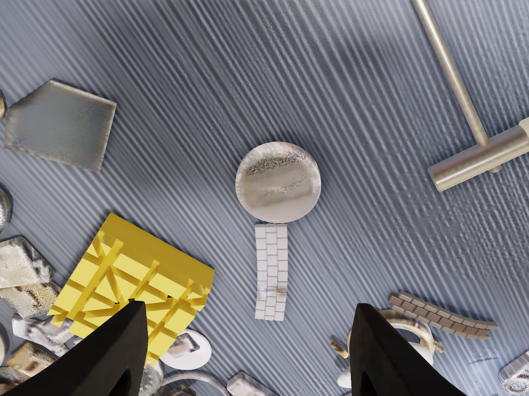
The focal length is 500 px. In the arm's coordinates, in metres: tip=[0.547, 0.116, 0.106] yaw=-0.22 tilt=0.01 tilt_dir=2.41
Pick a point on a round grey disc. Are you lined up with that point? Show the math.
Round grey disc: pixel (270, 189)
Where the gripper would land: (263, 176)
Gap right in the image ≈ 0.003 m
Gap up in the image ≈ -0.004 m
Image right, in the arm's axes = (cos(yaw), sin(yaw)) = (cos(-0.22), sin(-0.22)) = (0.976, -0.218)
Image up, in the arm's axes = (-sin(yaw), cos(yaw)) = (0.218, 0.976)
Move = gap right · image right + gap up · image up = 0.003 · (0.976, -0.218) + (-0.004) · (0.218, 0.976) = (0.002, -0.005) m
Goal = tip + move = (0.547, 0.116) + (0.002, -0.005) = (0.549, 0.111) m
Length of the move = √(0.002² + (-0.005)²) = 0.005 m
Lined up (within 0.02 m)? 0.005 < 0.02, so yes
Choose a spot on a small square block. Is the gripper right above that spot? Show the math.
Small square block: pixel (16, 251)
Where the gripper would land: (263, 176)
Gap right in the image ≈ -0.101 m
Gap up in the image ≈ -0.044 m
Image right, in the arm's axes = (cos(yaw), sin(yaw)) = (cos(-0.22), sin(-0.22)) = (0.976, -0.218)
Image up, in the arm's axes = (-sin(yaw), cos(yaw)) = (0.218, 0.976)
Move = gap right · image right + gap up · image up = -0.101 · (0.976, -0.218) + (-0.044) · (0.218, 0.976) = (-0.108, -0.021) m
Goal = tip + move = (0.547, 0.116) + (-0.108, -0.021) = (0.439, 0.095) m
Length of the move = √((-0.108)² + (-0.021)²) = 0.110 m
Lined up (within 0.02 m)? 0.110 ≥ 0.02, so no
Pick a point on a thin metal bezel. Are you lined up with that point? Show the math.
Thin metal bezel: pixel (179, 377)
Where the gripper would land: (263, 176)
Gap right in the image ≈ -0.035 m
Gap up in the image ≈ -0.115 m
Image right, in the arm's axes = (cos(yaw), sin(yaw)) = (cos(-0.22), sin(-0.22)) = (0.976, -0.218)
Image up, in the arm's axes = (-sin(yaw), cos(yaw)) = (0.218, 0.976)
Move = gap right · image right + gap up · image up = -0.035 · (0.976, -0.218) + (-0.115) · (0.218, 0.976) = (-0.059, -0.105) m
Goal = tip + move = (0.547, 0.116) + (-0.059, -0.105) = (0.488, 0.011) m
Length of the move = √((-0.059)² + (-0.105)²) = 0.120 m
Lined up (within 0.02 m)? 0.120 ≥ 0.02, so no
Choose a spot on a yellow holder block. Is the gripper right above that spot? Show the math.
Yellow holder block: pixel (153, 281)
Where the gripper would land: (263, 176)
Gap right in the image ≈ -0.040 m
Gap up in the image ≈ -0.043 m
Image right, in the arm's axes = (cos(yaw), sin(yaw)) = (cos(-0.22), sin(-0.22)) = (0.976, -0.218)
Image up, in the arm's axes = (-sin(yaw), cos(yaw)) = (0.218, 0.976)
Move = gap right · image right + gap up · image up = -0.040 · (0.976, -0.218) + (-0.043) · (0.218, 0.976) = (-0.048, -0.033) m
Goal = tip + move = (0.547, 0.116) + (-0.048, -0.033) = (0.499, 0.083) m
Length of the move = √((-0.048)² + (-0.033)²) = 0.058 m
Lined up (within 0.02 m)? 0.058 ≥ 0.02, so no
